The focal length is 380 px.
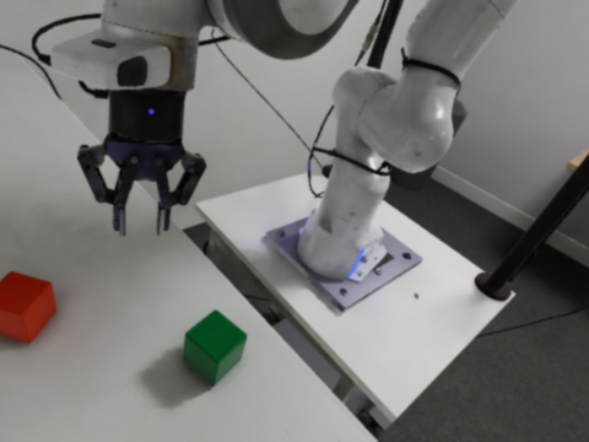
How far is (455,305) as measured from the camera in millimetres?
868

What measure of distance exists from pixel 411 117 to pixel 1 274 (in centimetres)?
59.2

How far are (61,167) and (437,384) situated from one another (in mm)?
1564

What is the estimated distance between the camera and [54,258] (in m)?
0.493

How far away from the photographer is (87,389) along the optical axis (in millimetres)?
375

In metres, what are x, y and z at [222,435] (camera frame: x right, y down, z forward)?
(-0.073, 0.216, 0.378)

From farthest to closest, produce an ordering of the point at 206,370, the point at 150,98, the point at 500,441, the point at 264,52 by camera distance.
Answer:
the point at 500,441
the point at 206,370
the point at 150,98
the point at 264,52

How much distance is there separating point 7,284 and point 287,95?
173.0cm

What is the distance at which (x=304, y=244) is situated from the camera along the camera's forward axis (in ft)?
2.682

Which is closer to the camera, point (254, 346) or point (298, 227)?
point (254, 346)

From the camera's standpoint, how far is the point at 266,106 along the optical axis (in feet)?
6.164

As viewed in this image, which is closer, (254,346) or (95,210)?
(254,346)

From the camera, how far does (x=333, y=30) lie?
310mm

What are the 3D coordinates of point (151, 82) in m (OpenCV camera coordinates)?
(-0.125, -0.121, 0.322)

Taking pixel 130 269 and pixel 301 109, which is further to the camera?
pixel 301 109

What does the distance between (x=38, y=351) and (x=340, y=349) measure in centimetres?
47.5

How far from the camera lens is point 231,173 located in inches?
77.81

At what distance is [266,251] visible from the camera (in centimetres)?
84.0

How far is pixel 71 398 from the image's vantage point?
14.35 inches

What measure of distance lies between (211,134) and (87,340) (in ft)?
4.664

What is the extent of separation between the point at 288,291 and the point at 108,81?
0.557m

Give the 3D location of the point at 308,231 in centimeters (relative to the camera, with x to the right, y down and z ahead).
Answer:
(2.9, 2.2, 81.6)

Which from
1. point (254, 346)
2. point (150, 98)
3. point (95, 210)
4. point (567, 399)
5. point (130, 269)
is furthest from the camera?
point (567, 399)
